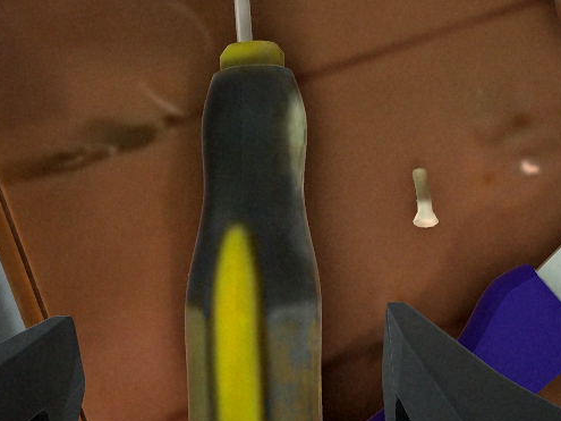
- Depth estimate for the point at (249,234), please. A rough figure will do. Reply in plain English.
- 5 inches from the camera.
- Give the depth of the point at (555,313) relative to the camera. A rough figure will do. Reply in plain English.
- 5 inches from the camera.
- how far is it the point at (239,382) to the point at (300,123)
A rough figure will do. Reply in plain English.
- Roughly 2 inches.
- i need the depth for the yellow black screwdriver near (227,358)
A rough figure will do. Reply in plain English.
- I'd say 5 inches.
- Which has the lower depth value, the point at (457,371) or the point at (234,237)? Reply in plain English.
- the point at (457,371)
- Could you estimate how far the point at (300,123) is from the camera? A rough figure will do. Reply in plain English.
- The camera is 5 inches from the point at (300,123).
